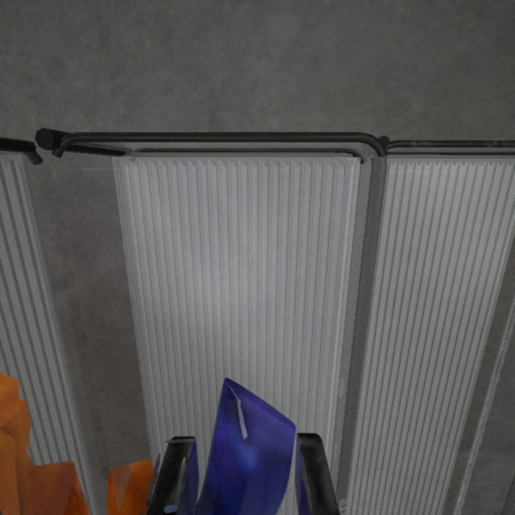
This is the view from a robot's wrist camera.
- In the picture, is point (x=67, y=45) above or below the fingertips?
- Above
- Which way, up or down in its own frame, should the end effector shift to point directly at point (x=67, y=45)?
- Up
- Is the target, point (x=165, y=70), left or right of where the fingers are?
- Left
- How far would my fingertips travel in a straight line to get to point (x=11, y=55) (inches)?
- 7.3 in
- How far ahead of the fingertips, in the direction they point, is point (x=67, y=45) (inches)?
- 3.3 in
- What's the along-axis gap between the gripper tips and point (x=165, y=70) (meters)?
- 0.076 m
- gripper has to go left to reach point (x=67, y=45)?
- Yes
